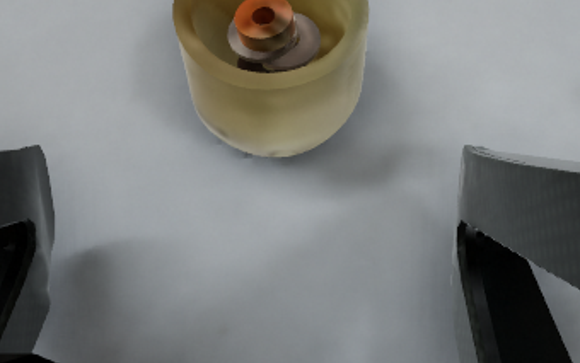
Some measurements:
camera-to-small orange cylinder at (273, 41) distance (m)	0.107
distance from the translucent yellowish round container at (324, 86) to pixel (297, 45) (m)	0.013
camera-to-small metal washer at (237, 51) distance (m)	0.111
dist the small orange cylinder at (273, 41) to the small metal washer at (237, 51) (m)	0.007
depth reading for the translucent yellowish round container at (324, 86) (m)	0.103
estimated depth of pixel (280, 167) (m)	0.114
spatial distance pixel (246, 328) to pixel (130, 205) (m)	0.027
